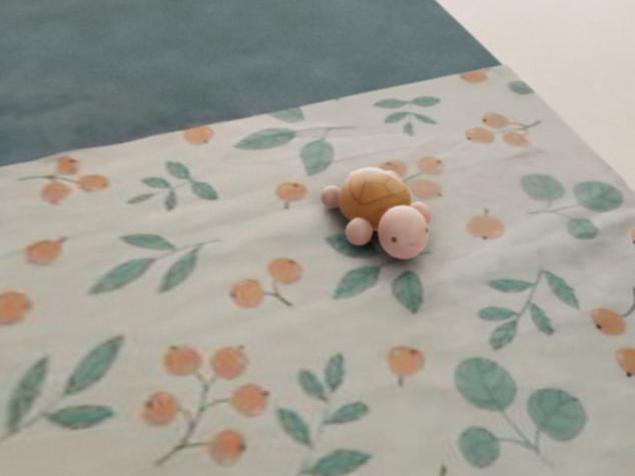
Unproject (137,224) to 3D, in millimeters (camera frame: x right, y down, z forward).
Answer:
(-118, -9, 488)

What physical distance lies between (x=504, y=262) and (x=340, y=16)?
1.157 feet

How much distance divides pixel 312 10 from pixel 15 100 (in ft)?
0.946

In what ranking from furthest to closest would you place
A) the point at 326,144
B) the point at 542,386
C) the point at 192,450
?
the point at 326,144
the point at 542,386
the point at 192,450

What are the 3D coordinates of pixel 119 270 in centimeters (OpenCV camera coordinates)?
(-12.1, 2.0, 45.7)

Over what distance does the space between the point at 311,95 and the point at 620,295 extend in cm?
29.1

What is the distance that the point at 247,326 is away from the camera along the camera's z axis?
423mm

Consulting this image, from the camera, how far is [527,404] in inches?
15.08

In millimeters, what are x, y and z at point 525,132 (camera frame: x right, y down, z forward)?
(159, -81, 564)

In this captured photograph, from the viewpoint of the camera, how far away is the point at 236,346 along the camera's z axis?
0.412 meters

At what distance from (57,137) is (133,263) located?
16.1cm

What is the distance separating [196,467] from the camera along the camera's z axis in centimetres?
35.8

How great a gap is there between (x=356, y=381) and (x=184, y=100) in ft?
1.007

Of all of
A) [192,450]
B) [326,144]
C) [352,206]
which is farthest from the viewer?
[326,144]

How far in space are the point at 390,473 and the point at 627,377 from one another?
14.3 centimetres

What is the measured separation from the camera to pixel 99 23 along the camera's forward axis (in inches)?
27.63

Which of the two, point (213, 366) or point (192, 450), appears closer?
point (192, 450)

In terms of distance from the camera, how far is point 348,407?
383mm

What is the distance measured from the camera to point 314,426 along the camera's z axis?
37.4cm

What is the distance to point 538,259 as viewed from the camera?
1.511 feet

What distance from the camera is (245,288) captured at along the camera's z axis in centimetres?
44.5

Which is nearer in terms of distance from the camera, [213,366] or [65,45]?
[213,366]

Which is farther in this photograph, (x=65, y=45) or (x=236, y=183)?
(x=65, y=45)
